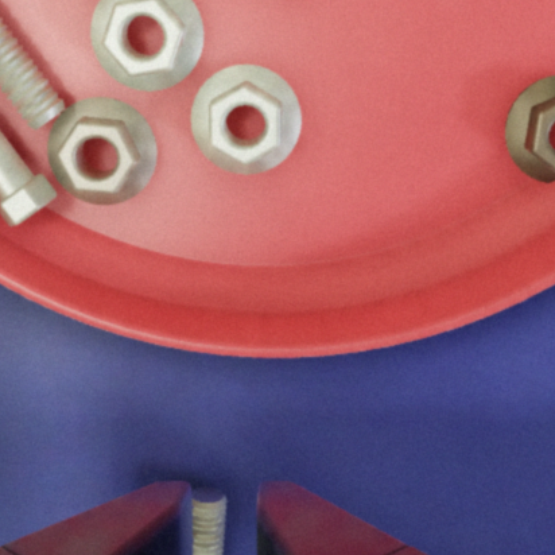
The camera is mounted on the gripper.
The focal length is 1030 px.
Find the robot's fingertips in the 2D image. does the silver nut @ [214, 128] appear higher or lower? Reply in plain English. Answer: In the 2D image, the silver nut @ [214, 128] appears higher than the robot's fingertips.
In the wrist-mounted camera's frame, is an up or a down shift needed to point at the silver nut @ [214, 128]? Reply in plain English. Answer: Seen from the hand camera, aiming at the silver nut @ [214, 128] calls for a shift up.
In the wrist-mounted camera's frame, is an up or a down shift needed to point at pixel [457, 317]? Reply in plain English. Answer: Seen from the hand camera, aiming at pixel [457, 317] calls for a shift up.
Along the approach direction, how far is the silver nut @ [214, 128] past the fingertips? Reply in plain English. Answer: The axial distance from the jaws to the silver nut @ [214, 128] is 1.8 centimetres.
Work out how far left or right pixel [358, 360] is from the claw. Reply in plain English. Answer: Taken left-right from the claw, pixel [358, 360] is located 1.7 centimetres right.
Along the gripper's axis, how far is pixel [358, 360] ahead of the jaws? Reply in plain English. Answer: In the gripper's forward direction, the gap from the tips to pixel [358, 360] measures 2.6 centimetres.
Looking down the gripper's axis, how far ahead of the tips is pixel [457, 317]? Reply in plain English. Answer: The axial distance from the jaws to pixel [457, 317] is 1.4 centimetres.
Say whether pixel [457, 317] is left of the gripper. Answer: No
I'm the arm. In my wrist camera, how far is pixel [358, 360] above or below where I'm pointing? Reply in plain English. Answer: In the end effector frame, the vertical misalignment between the approach axis and pixel [358, 360] is 0.8 centimetres up.
